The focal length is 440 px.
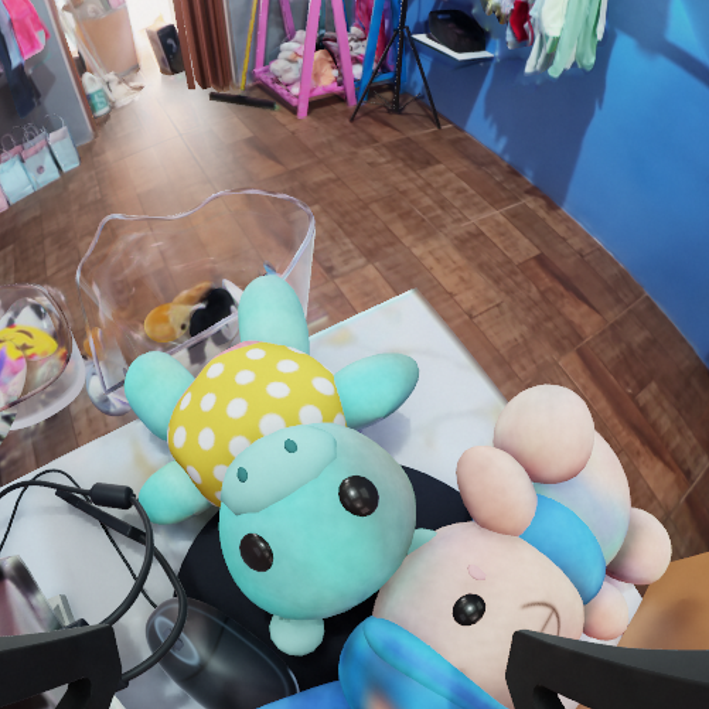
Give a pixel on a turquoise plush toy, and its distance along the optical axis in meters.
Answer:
(290, 476), 0.154 meters

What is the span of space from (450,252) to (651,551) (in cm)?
132.4

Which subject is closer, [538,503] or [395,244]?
[538,503]

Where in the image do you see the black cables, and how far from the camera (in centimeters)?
(118, 493), 20.4 centimeters

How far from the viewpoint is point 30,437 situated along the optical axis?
3.304 feet

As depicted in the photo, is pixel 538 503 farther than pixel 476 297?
No

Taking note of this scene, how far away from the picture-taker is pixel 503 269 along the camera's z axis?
4.550 feet

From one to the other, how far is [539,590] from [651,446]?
4.081ft

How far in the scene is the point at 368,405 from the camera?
22.2 centimetres

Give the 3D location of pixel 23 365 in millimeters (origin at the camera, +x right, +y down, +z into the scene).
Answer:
(-832, 27, 896)

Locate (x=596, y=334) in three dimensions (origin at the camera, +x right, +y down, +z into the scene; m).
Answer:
(0.775, -0.064, 1.272)

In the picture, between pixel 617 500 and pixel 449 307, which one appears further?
pixel 449 307

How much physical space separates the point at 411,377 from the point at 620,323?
1382 millimetres

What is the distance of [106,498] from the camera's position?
0.20 meters

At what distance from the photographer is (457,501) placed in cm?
25.7

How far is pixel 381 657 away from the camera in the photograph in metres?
0.14

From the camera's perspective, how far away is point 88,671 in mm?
60

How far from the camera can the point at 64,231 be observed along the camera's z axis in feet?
4.71

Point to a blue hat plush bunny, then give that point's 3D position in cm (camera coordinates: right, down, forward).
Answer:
(432, 640), at (3.1, 10.7, 14.1)

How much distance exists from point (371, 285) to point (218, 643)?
3.935 feet
